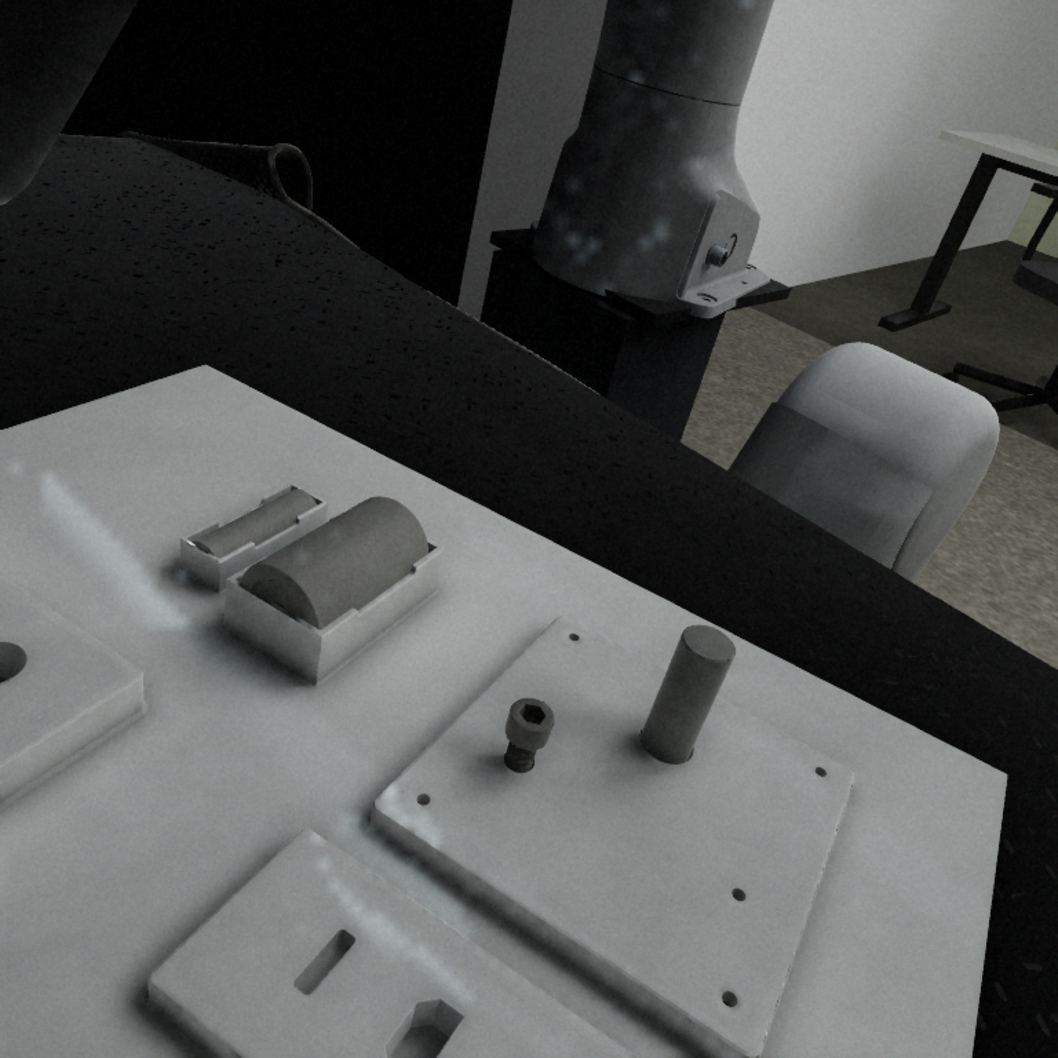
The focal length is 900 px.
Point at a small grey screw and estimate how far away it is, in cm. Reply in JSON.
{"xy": [533, 734], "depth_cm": 24.7}
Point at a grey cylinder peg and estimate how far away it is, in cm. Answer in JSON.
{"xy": [674, 711], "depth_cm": 26.5}
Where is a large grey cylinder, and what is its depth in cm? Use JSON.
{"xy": [379, 539], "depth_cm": 29.7}
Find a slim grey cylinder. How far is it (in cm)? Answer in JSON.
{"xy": [262, 520], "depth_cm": 31.9}
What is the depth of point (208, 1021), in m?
0.18
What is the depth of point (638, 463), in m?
0.46
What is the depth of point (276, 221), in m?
0.65
